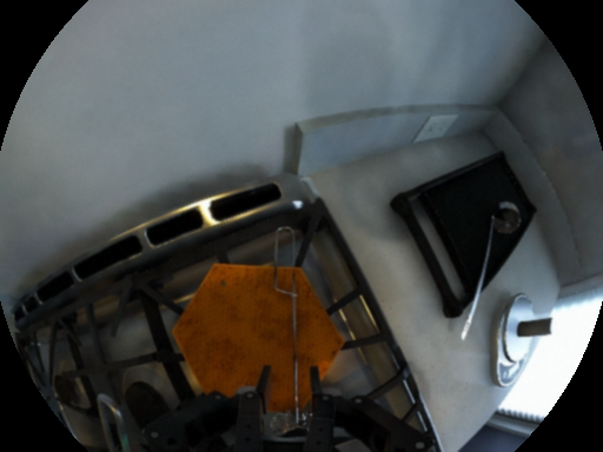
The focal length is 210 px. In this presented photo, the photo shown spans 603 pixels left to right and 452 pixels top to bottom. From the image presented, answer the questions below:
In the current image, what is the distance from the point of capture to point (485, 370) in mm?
232

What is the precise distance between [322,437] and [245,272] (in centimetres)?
18.4

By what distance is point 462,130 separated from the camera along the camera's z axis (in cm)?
43.0

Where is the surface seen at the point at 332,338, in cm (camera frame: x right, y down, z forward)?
(3.4, 12.1, 20.6)

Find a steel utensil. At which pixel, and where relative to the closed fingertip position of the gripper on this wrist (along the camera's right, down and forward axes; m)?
[505, 212], offset (0.432, -0.145, 0.159)

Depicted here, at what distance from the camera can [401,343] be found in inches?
9.99

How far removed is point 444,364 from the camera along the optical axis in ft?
0.789

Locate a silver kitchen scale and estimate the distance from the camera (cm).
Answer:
(510, 347), 21.1 cm

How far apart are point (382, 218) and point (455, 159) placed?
0.964 feet

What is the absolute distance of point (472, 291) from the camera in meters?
0.262

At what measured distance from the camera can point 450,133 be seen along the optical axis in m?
0.421

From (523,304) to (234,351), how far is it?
0.525 m

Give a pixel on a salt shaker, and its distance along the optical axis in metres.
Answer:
(521, 328), 0.213 metres

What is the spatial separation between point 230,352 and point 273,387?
0.200 feet

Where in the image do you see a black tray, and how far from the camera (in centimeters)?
(446, 208), 32.0 centimeters

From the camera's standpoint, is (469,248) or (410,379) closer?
(410,379)

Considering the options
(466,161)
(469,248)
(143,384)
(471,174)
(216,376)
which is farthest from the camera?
(466,161)

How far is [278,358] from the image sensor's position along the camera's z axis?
19.6cm

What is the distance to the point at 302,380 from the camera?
0.614ft

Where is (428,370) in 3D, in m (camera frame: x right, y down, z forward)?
(0.196, 0.224, 0.238)

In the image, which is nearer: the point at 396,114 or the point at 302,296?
the point at 302,296
